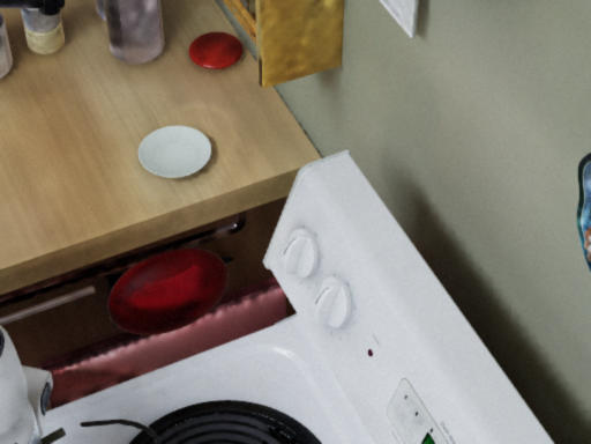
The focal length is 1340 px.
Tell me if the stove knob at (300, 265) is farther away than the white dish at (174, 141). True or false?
false
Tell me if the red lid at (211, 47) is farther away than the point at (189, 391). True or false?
true
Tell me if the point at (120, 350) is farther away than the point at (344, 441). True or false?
true
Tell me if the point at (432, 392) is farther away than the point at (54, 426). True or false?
false
